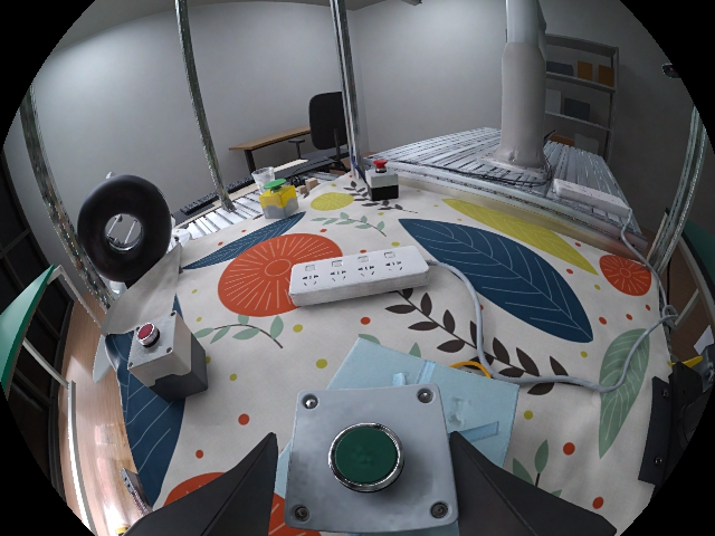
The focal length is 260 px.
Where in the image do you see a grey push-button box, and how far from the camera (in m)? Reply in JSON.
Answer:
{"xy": [153, 353], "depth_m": 0.212}

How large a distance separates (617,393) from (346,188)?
77.9cm

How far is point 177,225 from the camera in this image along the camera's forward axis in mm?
728

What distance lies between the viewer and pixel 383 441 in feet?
0.268

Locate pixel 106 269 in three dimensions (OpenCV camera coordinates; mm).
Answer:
(-543, 4, 372)

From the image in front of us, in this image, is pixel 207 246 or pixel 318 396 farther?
pixel 207 246

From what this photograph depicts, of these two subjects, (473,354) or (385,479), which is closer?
(385,479)

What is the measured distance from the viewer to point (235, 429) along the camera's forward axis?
22.4 cm

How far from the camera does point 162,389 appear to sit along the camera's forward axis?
0.228 m

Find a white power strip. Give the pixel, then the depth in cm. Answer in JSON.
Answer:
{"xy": [318, 286], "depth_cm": 35.8}

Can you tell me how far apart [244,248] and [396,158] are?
0.509 metres

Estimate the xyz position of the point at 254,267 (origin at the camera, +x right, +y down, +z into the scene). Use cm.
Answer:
(-19.8, -0.1, 46.8)

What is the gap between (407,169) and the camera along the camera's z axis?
2.236 ft

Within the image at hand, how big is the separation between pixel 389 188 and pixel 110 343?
708 millimetres

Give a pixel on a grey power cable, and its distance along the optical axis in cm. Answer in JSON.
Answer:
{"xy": [476, 300], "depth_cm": 31.2}

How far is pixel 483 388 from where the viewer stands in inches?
6.73

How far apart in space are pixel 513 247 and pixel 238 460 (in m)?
0.540

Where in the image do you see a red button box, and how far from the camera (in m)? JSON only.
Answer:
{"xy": [388, 181], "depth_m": 0.619}

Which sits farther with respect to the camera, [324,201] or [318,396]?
[324,201]

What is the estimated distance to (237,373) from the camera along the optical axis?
284mm

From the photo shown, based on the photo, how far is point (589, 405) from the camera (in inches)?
6.81
